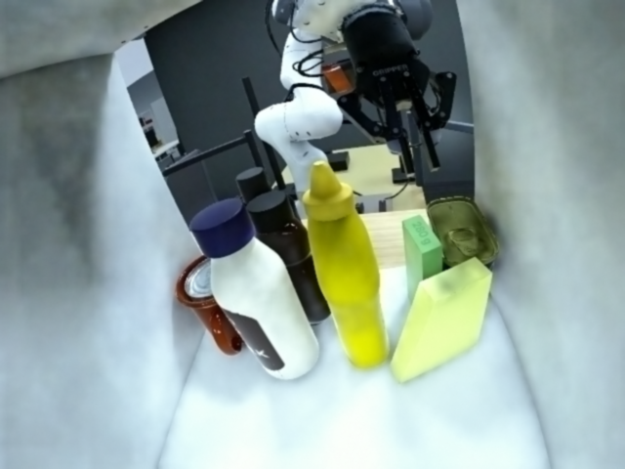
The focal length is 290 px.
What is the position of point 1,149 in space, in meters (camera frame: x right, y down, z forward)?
(-0.211, -0.057, 0.107)

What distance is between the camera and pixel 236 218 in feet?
0.57

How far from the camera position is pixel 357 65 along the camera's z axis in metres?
0.27

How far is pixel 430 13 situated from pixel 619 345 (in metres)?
0.46

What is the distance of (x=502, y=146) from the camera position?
0.618 ft

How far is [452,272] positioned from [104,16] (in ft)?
1.03

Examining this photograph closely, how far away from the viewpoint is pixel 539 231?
0.510ft

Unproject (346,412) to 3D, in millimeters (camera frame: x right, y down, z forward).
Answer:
(28, 150, 210)

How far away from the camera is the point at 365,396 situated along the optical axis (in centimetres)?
21.8

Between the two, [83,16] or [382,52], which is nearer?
[83,16]

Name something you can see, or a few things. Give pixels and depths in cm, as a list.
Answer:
- pale yellow block (459, 307): 18.2 cm
- yellow mustard bottle (364, 346): 22.2 cm
- white bottle (271, 308): 19.8 cm

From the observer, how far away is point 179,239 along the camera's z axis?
1.027 ft

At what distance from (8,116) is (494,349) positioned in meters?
0.44

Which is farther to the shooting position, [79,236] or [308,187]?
[308,187]

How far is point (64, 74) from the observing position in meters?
0.16

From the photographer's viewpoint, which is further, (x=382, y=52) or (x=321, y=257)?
(x=382, y=52)

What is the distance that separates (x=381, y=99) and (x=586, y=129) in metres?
0.21

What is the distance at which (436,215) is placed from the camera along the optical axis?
27.2 cm
